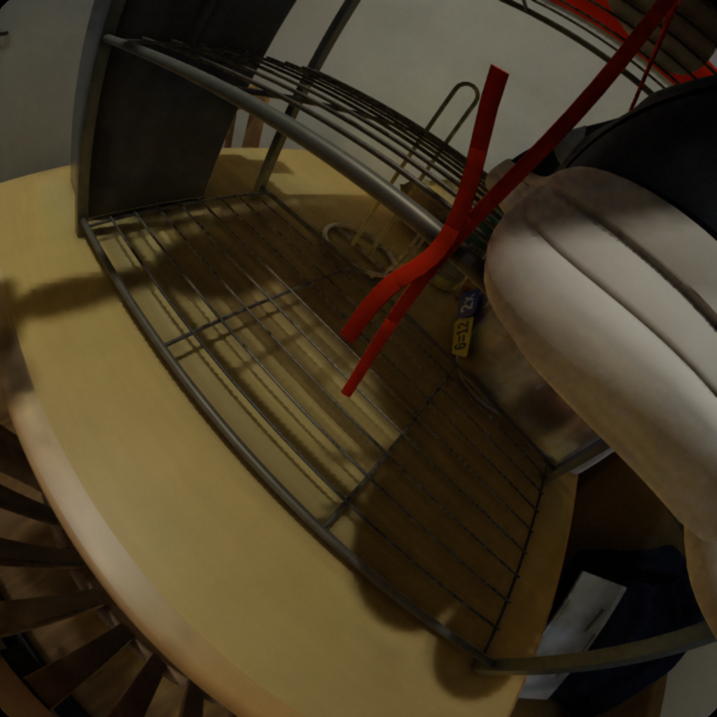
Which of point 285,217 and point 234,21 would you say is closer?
point 234,21

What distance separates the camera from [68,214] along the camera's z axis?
11.55 inches

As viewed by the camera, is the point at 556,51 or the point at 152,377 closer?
the point at 152,377

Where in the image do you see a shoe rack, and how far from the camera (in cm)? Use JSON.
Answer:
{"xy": [381, 192], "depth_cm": 10.0}

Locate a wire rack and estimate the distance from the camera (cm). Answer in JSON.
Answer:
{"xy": [332, 225], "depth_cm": 53.0}

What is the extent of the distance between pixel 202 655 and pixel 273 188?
63.1cm

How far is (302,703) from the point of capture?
5.98 inches

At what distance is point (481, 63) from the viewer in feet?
1.765

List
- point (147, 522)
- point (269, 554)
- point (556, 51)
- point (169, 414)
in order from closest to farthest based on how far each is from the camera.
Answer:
point (147, 522) → point (269, 554) → point (169, 414) → point (556, 51)

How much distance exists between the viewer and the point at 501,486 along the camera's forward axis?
374mm

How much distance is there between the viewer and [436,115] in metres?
0.363

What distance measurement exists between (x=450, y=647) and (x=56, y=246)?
563 millimetres

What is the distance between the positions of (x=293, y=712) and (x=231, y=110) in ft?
1.959

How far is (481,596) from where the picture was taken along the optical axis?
26.8 centimetres

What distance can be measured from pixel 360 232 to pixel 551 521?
0.499 m

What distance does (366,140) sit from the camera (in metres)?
0.782

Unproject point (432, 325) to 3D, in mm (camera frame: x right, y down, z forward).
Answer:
(111, -50, 508)

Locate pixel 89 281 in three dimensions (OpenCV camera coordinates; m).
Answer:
(-0.269, -0.077, 0.267)

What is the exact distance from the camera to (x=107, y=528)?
17.0 centimetres
